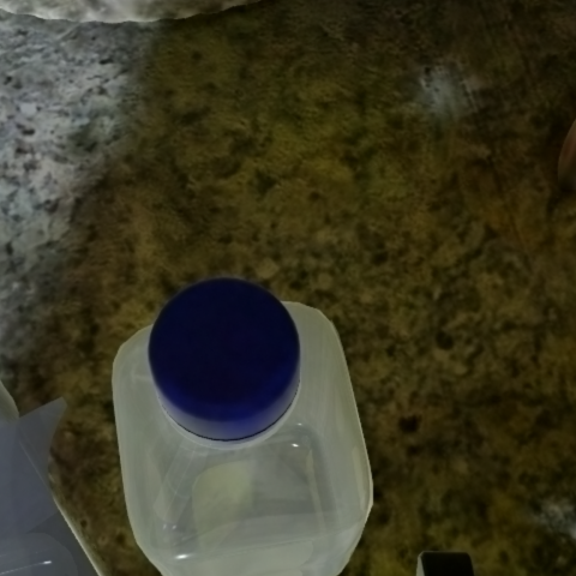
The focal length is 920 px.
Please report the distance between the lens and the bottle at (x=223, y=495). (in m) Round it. The camera is separated from the bottle at (x=223, y=495) by 0.20 m.
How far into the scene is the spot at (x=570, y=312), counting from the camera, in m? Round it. The estimated depth of the spot at (x=570, y=312) from the camera is 0.38 m.
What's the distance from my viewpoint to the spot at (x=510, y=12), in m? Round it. The spot at (x=510, y=12) sits 0.44 m from the camera.
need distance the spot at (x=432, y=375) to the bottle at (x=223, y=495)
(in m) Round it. The segment joining the spot at (x=432, y=375) and the bottle at (x=223, y=495) has a length of 0.18 m.
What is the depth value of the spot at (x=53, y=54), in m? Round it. The camera is separated from the spot at (x=53, y=54) by 0.43 m.
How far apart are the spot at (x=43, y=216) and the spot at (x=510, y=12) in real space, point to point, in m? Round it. The distance of the spot at (x=43, y=216) from the spot at (x=510, y=12) is about 0.24 m.
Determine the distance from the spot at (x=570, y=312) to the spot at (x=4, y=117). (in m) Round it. The straight-line distance between the spot at (x=570, y=312) and the spot at (x=4, y=117) is 0.26 m.
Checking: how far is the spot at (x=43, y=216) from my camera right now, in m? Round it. The estimated depth of the spot at (x=43, y=216) from the camera is 0.40 m.
